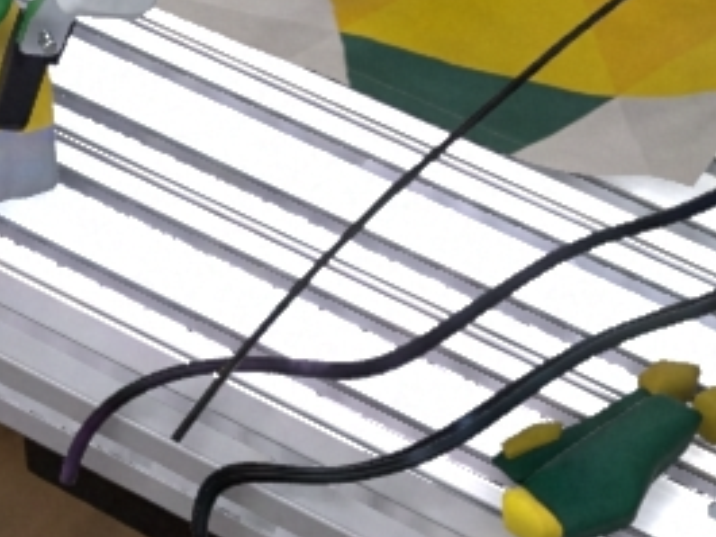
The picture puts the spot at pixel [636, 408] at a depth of 1.29 metres.
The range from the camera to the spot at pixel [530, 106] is 1.45 metres.
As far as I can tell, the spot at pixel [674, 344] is 1.35 metres from the camera.
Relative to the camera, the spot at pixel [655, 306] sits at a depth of 1.36 metres.
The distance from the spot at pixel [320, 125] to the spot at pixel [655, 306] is 0.17 metres.
